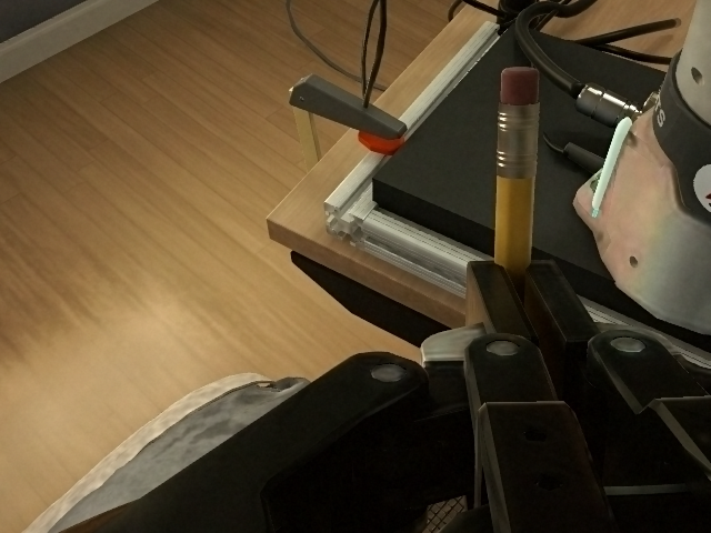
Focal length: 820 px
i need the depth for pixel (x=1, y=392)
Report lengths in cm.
142.6 cm
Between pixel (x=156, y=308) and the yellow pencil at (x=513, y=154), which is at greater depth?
Pixel (x=156, y=308)
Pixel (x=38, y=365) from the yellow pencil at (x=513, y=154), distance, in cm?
144.9 cm
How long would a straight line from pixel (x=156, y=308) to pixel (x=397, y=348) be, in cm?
45.9 cm
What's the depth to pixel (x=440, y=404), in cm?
12.1 cm
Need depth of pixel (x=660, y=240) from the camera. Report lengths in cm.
49.9 cm
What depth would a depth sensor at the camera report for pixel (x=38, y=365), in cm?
145.9 cm
